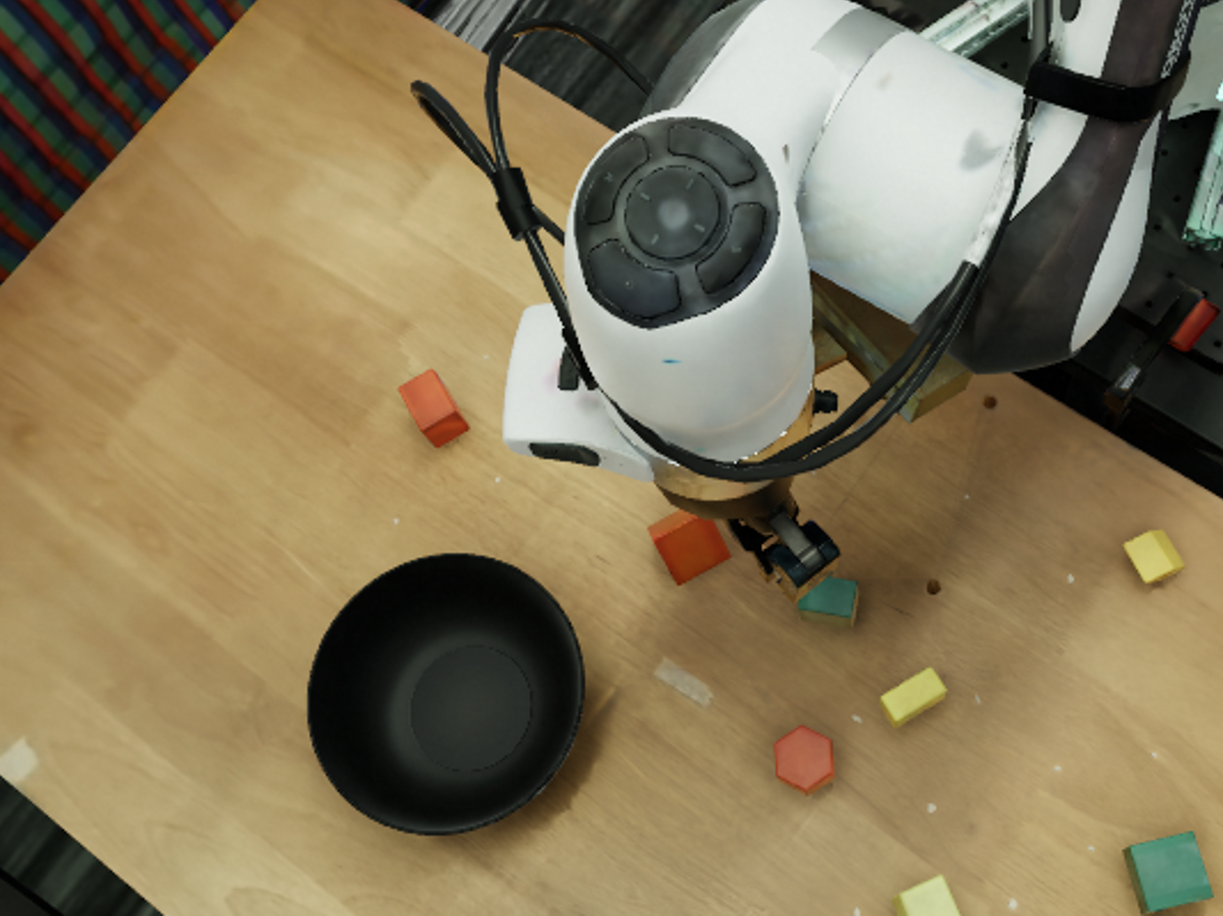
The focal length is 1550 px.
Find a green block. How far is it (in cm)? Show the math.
Location: (1175, 880)
Edge pixels: (1131, 881), (1204, 863)
Size in pixels = √((1204 − 1131)² + (881 − 863)²) = 75 px
Actual size ≈ 4.3 cm
Distance from the camera = focal length × actual size ÷ size in pixels = 1550 × 4.3 ÷ 75 = 88.9 cm
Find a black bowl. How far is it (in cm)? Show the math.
Location: (485, 703)
Edge pixels: (446, 553), (446, 835)
Size in pixels = 835 − 553 = 282 px
Actual size ≈ 17.1 cm
Distance from the camera = focal length × actual size ÷ size in pixels = 1550 × 17.1 ÷ 282 = 94.0 cm
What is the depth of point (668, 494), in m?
0.699
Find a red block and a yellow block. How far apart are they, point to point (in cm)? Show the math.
Red block: at (425, 402), depth ≈ 102.8 cm
Yellow block: at (925, 680), depth ≈ 94.3 cm
Gap across the image ≈ 36.3 cm
Depth gap = 102.8 − 94.3 = 8.5 cm
Distance = √(gap across the image² + depth gap²) = √(36.3² + 8.5²) = 37.3 cm
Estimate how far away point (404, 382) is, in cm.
107.8
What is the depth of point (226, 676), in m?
1.022
